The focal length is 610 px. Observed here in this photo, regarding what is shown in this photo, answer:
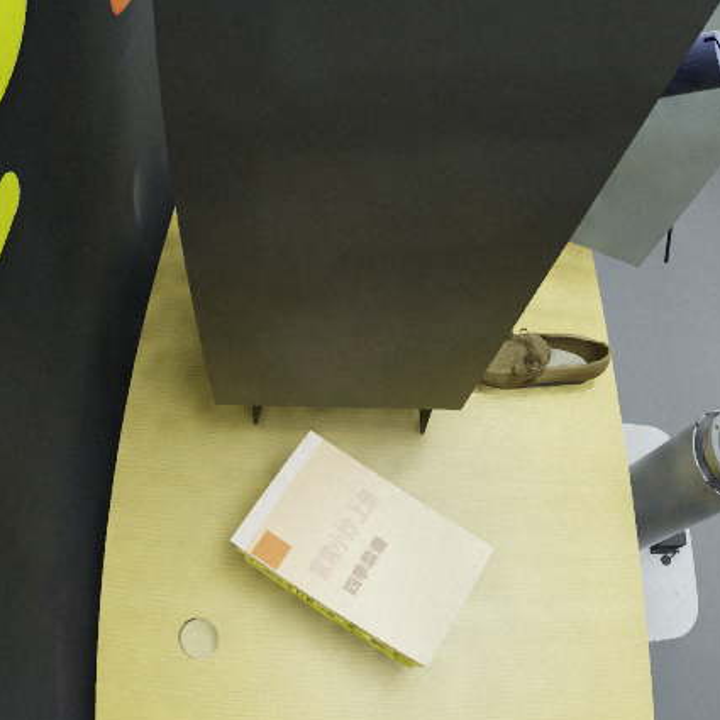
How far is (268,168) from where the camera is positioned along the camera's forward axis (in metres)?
0.418

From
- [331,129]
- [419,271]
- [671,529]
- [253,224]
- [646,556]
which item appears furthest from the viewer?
[646,556]

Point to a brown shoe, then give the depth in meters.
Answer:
(539, 358), 0.897 meters

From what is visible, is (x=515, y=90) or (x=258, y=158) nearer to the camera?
(x=515, y=90)

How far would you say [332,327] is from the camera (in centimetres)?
60.9

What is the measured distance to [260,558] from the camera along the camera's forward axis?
676 mm

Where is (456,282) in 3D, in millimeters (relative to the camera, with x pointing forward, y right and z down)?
(543, 85, -70)

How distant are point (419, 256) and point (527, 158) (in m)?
0.135

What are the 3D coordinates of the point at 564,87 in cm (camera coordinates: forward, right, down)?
(34.9, 12.4, -17.6)

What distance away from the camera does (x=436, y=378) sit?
0.713 metres

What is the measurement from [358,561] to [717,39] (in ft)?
2.087

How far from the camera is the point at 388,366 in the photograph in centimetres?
68.4

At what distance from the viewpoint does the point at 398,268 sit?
0.525 metres

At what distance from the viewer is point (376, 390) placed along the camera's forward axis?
73.7cm

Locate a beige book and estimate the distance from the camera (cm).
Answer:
(361, 541), 69.7 cm

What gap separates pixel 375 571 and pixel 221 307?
0.346m

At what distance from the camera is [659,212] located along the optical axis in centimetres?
82.9

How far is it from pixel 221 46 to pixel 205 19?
0.83 inches

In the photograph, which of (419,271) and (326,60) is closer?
(326,60)
